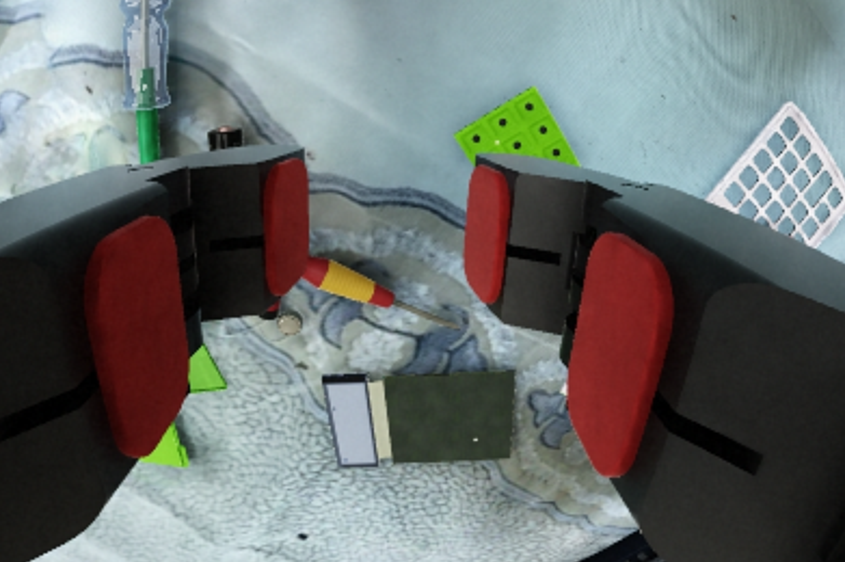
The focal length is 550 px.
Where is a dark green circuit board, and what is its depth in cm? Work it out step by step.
Pixel: (374, 411)
Opposite edges: (328, 421), (514, 417)
Size in the image = √((514 - 328)² + (421 - 417)²) = 186 px
Real size ≈ 9.4 cm
Distance = focal length × real size / size in the image = 550 × 9.4 / 186 = 27.8 cm
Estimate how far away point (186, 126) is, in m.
0.202
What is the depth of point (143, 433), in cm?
7.6
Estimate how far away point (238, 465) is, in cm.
30.0
